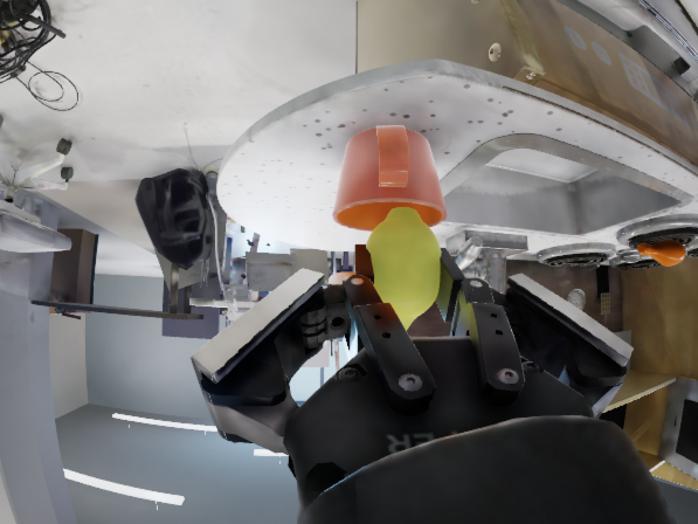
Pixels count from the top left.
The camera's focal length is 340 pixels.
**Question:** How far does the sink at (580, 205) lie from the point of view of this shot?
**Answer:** 13.3 in

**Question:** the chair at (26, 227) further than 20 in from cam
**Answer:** yes

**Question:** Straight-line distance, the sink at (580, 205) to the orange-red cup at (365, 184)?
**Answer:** 13.2 in

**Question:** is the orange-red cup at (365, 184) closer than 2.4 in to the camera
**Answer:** no

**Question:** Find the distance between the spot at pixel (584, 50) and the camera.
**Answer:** 5.3 in

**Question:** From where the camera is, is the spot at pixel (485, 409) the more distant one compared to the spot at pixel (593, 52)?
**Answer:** no

